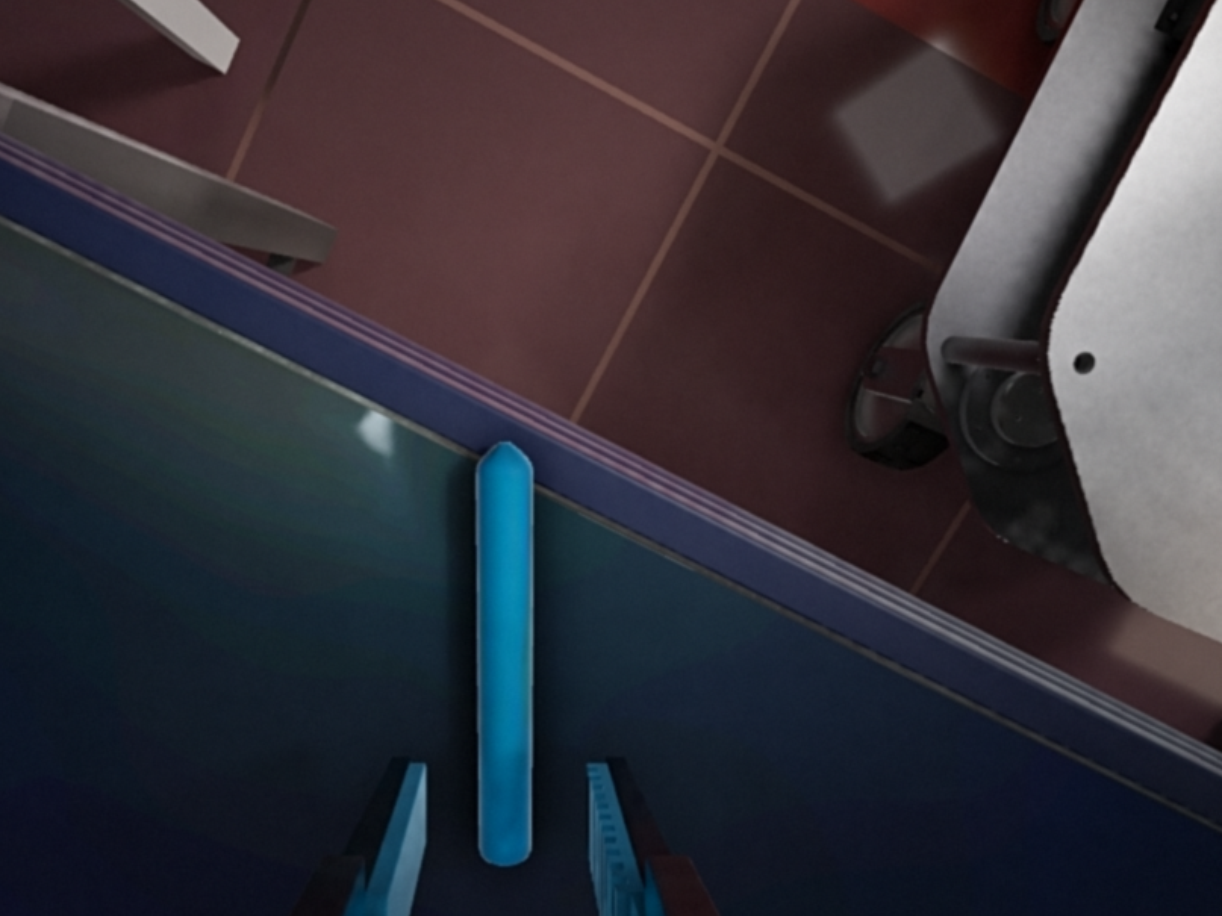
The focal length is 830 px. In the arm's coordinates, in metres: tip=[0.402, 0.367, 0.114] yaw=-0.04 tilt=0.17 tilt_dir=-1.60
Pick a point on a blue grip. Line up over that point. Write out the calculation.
Blue grip: at (509, 725)
Going straight down, the gripper lands at: (508, 745)
Error right in the image ≈ 0.001 m
Error up in the image ≈ 0.005 m
Image right, in the arm's axes = (cos(yaw), sin(yaw)) = (cos(-0.04), sin(-0.04)) = (0.999, -0.040)
Image up, in the arm's axes = (-sin(yaw), cos(yaw)) = (0.040, 0.999)
Move = error right * image right + error up * image up = 0.001 * (0.999, -0.040) + 0.005 * (0.040, 0.999) = (0.001, 0.005) m
Target = tip + move = (0.402, 0.367) + (0.001, 0.005) = (0.403, 0.372) m
Distance to move = sqrt(0.001^2 + 0.005^2) = 0.005 m
Lined up to begin with (within 0.02 m)? 0.005 < 0.02, so yes
